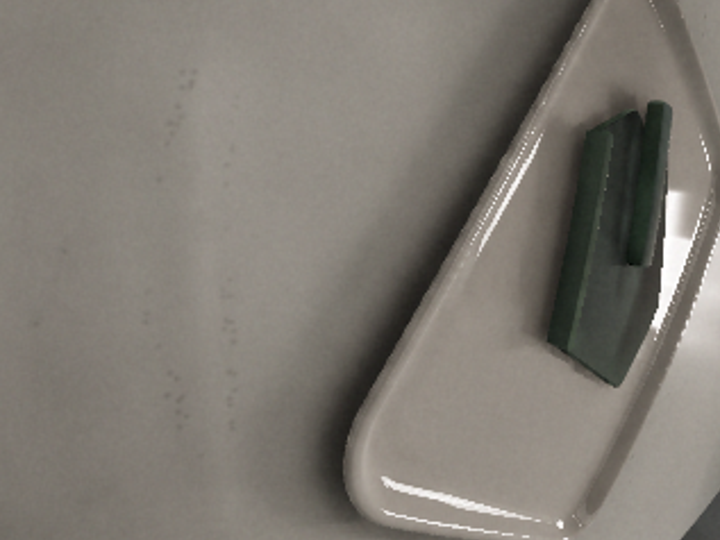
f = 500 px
Input: For this image, determine the depth of the spot at pixel (391, 1). I need it in cm.
Output: roughly 12.1 cm
Input: how far between the white tray at (439, 418) and the spot at pixel (562, 314)
I need it in cm.
Output: roughly 6.0 cm
Input: Hey, which is nearer the camera, the spot at pixel (171, 71) or the white tray at (439, 418)?
Output: the spot at pixel (171, 71)
Input: I want to know how far the dark green scoop at (625, 182) is from the camera. I need it in cm.
Output: roughly 18.7 cm
Input: Looking at this photo, what's the depth of the spot at pixel (562, 314) (cm)?
Output: roughly 17.4 cm
Input: What is the distance between the camera and the spot at pixel (330, 309) (cm)?
Output: roughly 13.2 cm
Input: Identify the one closer to the camera: the spot at pixel (62, 112) or the spot at pixel (705, 341).
Output: the spot at pixel (62, 112)
